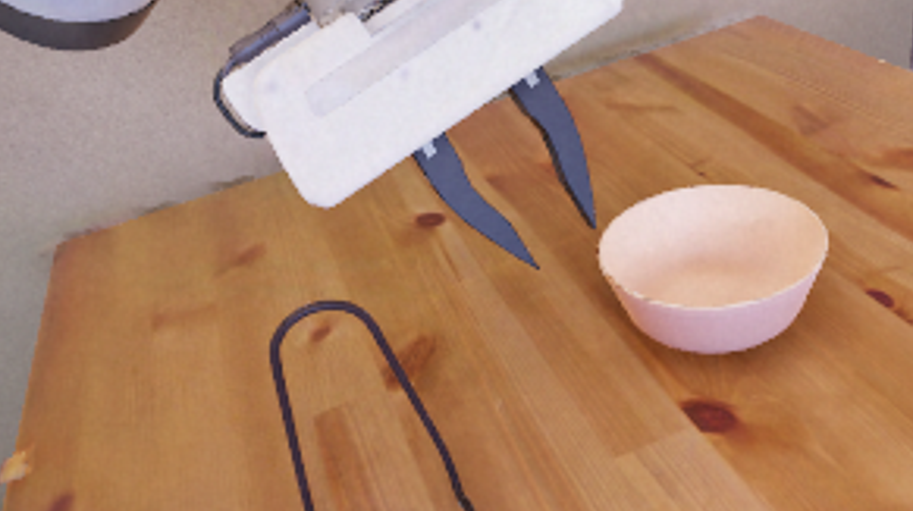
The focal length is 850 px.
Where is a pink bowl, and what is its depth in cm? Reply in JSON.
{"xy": [704, 299], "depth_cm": 52.5}
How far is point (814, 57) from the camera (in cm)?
79.3
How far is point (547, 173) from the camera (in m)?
0.705
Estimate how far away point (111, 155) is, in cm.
78.5
